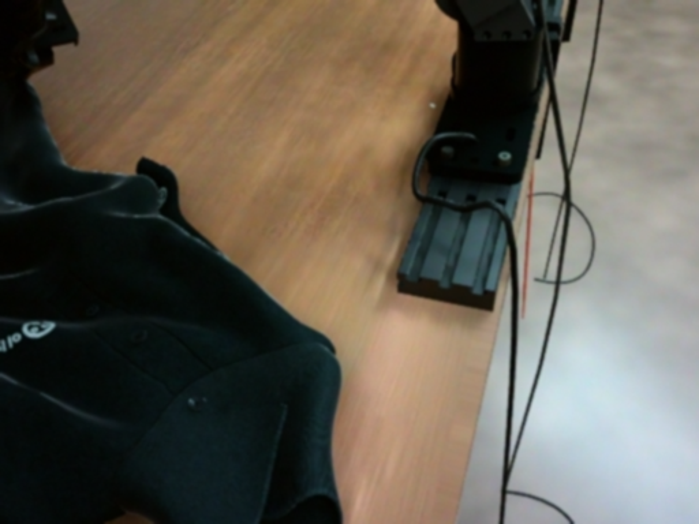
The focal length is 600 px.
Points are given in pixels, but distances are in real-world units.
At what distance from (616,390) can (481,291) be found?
905 mm

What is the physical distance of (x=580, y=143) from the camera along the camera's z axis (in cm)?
166.4

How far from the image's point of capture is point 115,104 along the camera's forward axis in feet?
1.981

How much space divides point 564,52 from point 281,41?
1621 millimetres

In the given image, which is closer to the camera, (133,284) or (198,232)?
(133,284)

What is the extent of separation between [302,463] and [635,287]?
1202 millimetres

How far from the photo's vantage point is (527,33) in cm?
40.6

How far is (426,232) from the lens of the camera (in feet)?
1.375

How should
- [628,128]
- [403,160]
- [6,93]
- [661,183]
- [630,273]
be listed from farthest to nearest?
[628,128] > [661,183] > [630,273] > [6,93] > [403,160]

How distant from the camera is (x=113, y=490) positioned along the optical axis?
30.7cm

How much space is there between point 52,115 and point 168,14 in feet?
0.734

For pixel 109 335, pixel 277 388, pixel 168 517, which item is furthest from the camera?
pixel 109 335

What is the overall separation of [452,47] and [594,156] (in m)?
1.146

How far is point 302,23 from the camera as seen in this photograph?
689 mm

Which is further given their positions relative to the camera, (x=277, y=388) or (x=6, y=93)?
(x=6, y=93)

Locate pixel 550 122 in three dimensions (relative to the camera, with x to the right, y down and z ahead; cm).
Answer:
(58.7, -40.8, 174.5)

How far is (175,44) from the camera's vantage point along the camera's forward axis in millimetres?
682

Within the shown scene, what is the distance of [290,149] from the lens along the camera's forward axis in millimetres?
526

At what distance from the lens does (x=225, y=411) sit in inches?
13.60

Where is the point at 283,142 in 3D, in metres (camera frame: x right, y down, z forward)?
(-0.059, -0.106, 0.533)

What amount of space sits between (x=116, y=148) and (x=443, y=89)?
30.9cm

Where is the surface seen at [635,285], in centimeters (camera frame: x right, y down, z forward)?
(62.6, 5.2, 131.1)
